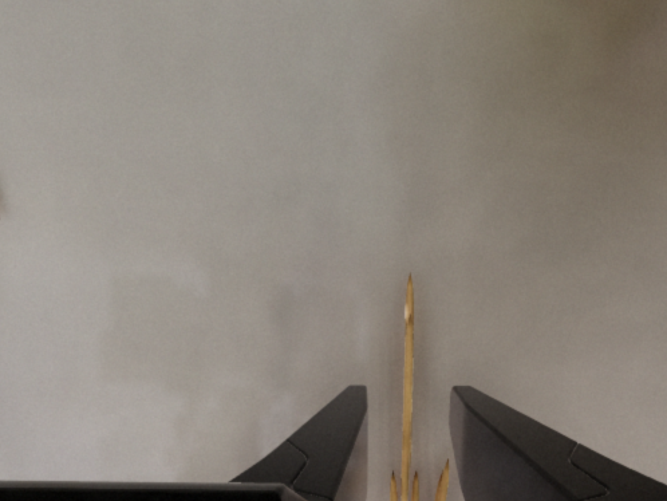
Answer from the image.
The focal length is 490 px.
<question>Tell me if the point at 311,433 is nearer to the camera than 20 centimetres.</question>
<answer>Yes</answer>
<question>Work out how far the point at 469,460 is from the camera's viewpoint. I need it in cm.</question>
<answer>About 9 centimetres.</answer>
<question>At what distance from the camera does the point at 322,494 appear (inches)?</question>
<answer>I'd say 2 inches.</answer>
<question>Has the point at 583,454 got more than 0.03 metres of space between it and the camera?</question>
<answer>Yes</answer>
